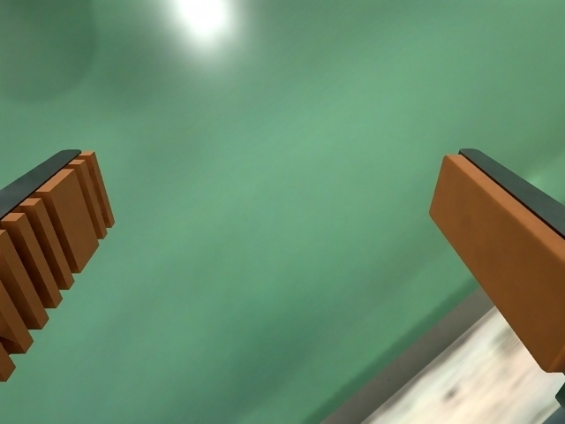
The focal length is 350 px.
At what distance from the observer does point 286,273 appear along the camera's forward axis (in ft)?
0.57

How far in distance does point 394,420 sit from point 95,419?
0.13 metres

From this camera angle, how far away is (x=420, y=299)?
0.17 m

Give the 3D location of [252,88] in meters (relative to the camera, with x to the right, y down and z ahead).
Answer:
(-0.016, -0.066, 0.189)

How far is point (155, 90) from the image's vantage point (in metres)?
0.19

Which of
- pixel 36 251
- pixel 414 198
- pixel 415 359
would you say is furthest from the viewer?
pixel 414 198

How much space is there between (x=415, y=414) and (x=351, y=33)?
0.19 meters

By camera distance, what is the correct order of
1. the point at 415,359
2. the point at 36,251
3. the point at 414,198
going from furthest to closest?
the point at 414,198 → the point at 415,359 → the point at 36,251

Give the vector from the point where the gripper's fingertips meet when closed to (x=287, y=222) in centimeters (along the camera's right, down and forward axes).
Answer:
(0.4, 1.1, 10.6)

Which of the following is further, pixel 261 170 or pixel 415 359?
pixel 261 170

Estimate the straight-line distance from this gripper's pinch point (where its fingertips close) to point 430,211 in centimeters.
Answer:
3.4

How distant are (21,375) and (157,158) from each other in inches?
4.74

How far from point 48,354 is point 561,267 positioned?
19.9 centimetres

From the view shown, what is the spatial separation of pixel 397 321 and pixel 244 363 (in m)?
0.08

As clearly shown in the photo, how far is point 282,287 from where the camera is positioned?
0.17m

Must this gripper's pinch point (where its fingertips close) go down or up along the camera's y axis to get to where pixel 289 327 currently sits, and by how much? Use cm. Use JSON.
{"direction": "down", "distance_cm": 6.1}

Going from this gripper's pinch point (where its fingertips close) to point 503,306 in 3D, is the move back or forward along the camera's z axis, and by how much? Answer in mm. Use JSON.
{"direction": "back", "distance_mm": 20}

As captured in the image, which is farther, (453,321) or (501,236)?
(453,321)

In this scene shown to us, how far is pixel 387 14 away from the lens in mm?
198

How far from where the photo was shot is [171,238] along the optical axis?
176 millimetres

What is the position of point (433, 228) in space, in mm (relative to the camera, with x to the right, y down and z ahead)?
(78, 8, 180)

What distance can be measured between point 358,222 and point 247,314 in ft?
0.24

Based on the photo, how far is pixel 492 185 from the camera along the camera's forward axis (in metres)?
0.06

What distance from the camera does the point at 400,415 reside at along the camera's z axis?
142mm

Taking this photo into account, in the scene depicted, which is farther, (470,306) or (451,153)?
(451,153)

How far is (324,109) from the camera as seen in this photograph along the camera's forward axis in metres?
0.19

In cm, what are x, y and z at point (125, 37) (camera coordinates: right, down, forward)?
(-8.6, -9.5, 19.1)
